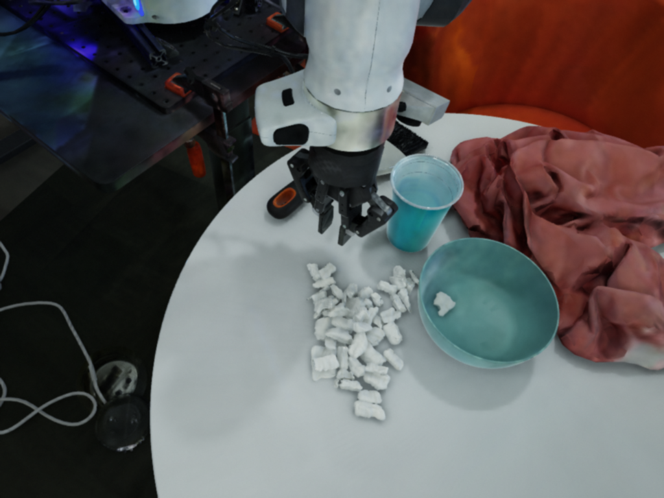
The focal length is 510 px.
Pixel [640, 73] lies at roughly 1.3 metres from the camera.
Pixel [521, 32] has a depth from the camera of 1.3 metres.
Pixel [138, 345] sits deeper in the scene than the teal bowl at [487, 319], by 0.7 metres.
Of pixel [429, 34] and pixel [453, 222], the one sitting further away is pixel [429, 34].
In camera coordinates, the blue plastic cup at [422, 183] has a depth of 0.7 metres.
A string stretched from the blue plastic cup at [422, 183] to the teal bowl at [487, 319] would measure 0.2 metres.
